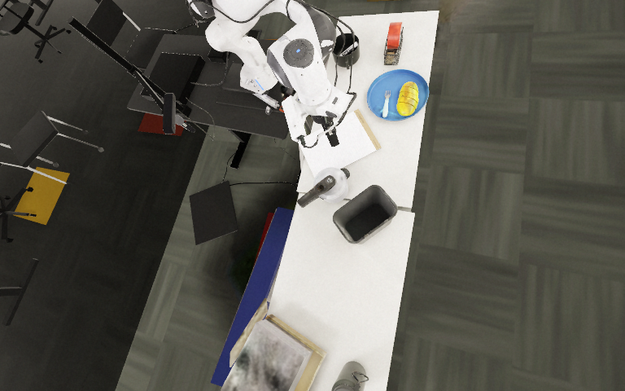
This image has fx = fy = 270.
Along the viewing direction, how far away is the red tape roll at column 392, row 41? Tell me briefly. 1145 mm or so.
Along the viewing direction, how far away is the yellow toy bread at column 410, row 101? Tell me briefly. 1091 mm or so.
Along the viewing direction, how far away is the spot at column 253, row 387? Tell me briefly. 861 mm or so.
